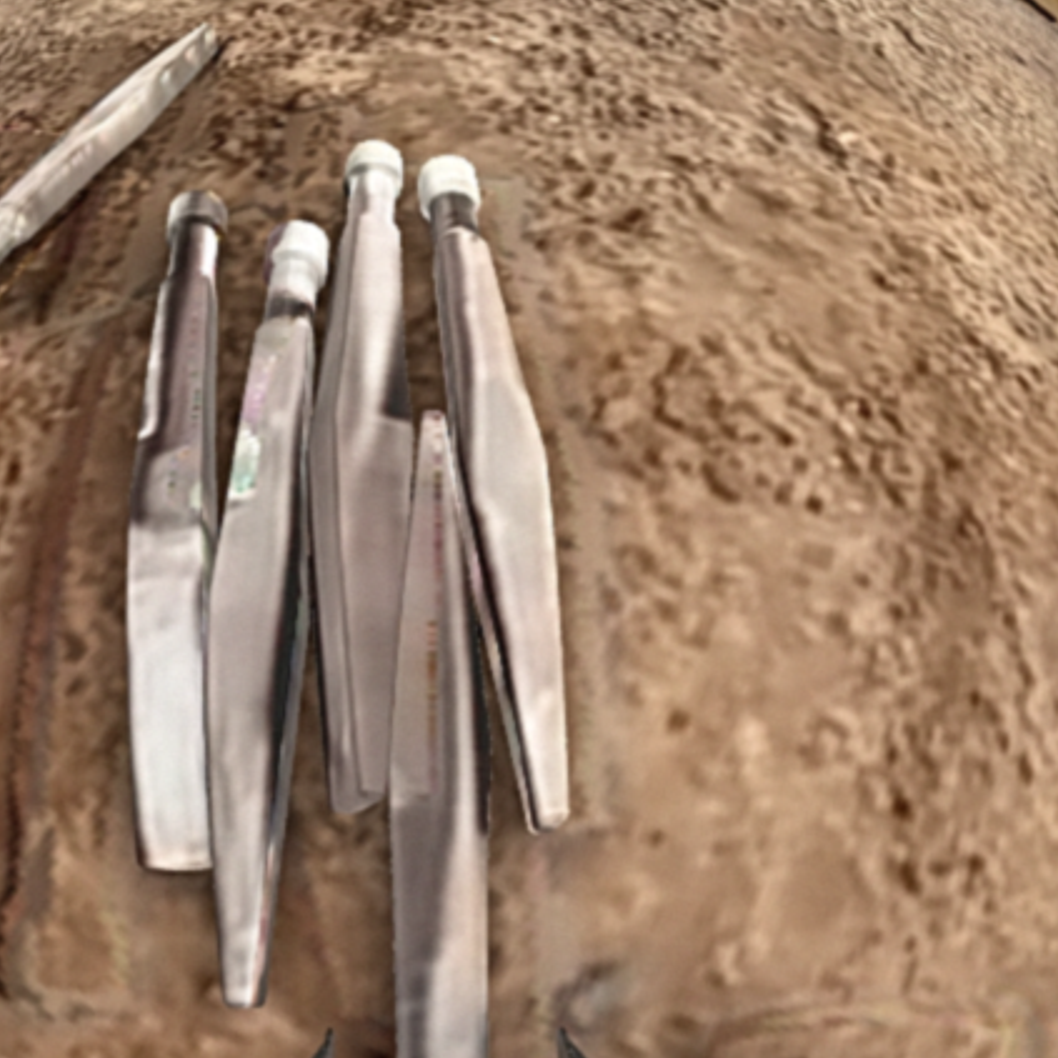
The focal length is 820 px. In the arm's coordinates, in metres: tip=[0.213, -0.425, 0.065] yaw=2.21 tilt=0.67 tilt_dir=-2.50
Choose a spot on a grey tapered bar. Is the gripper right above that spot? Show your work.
Grey tapered bar: pixel (453, 821)
Going straight down, the gripper lands at: (444, 1038)
Gap right in the picture ≈ 0.003 m
Gap up in the picture ≈ 0.040 m
Picture right, in the arm's axes = (cos(yaw), sin(yaw)) = (cos(2.21), sin(2.21)) = (-0.597, 0.803)
Picture up, in the arm's axes = (-sin(yaw), cos(yaw)) = (-0.803, -0.597)
Move = gap right × picture right + gap up × picture up = 0.003 × (-0.597, 0.803) + 0.040 × (-0.803, -0.597) = (-0.034, -0.021) m
Goal = tip + move = (0.213, -0.425) + (-0.034, -0.021) = (0.179, -0.446) m
Length of the move = √((-0.034)² + (-0.021)²) = 0.040 m
Lined up (within 0.02 m)? 0.040 ≥ 0.02, so no
